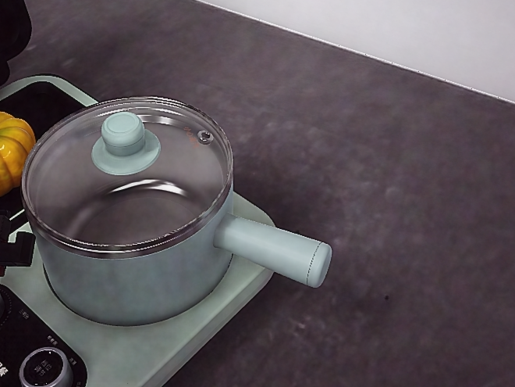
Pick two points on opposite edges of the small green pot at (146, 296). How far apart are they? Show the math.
Real size: about 19.9 cm
Edge pixels: (41, 256), (319, 241)
Apparent size = sqrt((319 - 41)^2 + (256 - 241)^2) = 278 px
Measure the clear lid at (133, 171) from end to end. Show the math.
Real size: about 15.5 cm
Edge pixels: (22, 194), (231, 152)
Apparent size = sqrt((231 - 22)^2 + (194 - 152)^2) = 213 px
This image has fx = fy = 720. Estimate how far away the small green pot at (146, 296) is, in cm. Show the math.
Distance from the camera = focal length * real size / apparent size = 720 * 19.9 / 278 = 51.5 cm
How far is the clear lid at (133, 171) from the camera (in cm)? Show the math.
Distance from the camera = focal length * real size / apparent size = 720 * 15.5 / 213 = 52.4 cm
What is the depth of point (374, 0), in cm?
84.3
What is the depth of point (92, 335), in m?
0.532
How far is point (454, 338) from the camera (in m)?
0.591
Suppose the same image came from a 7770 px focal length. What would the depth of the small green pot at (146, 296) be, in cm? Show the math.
Distance from the camera = focal length * real size / apparent size = 7770 * 19.9 / 278 = 556.2 cm
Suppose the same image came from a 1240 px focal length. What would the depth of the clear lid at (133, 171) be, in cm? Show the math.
Distance from the camera = focal length * real size / apparent size = 1240 * 15.5 / 213 = 90.2 cm
